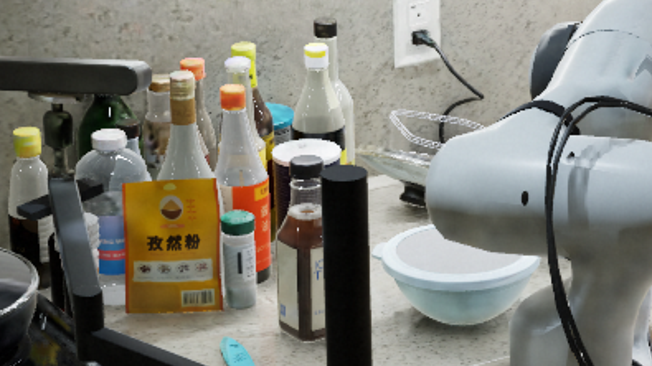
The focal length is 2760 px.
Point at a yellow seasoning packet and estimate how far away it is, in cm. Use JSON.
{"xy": [159, 259], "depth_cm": 330.3}
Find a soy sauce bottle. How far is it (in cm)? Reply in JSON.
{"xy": [319, 104], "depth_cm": 347.4}
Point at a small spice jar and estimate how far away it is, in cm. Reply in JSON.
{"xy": [233, 261], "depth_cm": 330.4}
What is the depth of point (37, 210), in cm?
255.4
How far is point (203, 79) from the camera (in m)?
3.56
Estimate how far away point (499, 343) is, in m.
3.21
